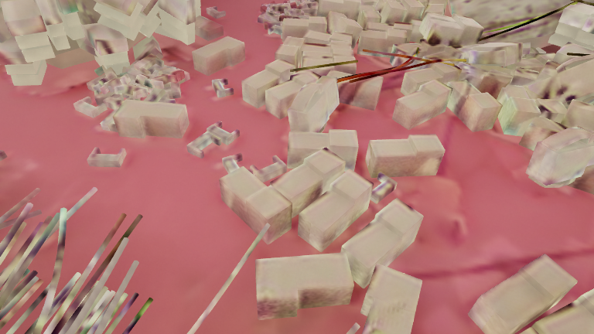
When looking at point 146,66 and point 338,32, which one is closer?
point 146,66

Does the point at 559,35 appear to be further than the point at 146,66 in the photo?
Yes

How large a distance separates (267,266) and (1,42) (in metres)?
0.146

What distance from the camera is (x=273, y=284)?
0.096 metres

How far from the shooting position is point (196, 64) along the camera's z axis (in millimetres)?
188

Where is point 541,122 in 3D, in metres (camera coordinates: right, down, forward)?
(0.095, -0.017, 0.152)

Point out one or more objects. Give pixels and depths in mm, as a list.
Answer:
- beige stepped block (386, 232): 109 mm

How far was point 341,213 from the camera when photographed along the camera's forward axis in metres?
0.113

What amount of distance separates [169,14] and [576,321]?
0.621 ft

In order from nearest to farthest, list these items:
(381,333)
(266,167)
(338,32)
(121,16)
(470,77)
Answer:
1. (381,333)
2. (266,167)
3. (121,16)
4. (470,77)
5. (338,32)

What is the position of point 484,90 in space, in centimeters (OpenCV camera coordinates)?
(8.5, -3.5, 17.7)

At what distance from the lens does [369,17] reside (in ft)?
0.721

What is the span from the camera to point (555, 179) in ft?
0.424

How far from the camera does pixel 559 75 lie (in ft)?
0.527

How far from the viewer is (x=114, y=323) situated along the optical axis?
9.2cm

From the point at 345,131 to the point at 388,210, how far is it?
39 mm

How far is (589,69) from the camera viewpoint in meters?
0.153

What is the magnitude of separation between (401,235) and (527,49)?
15.3cm
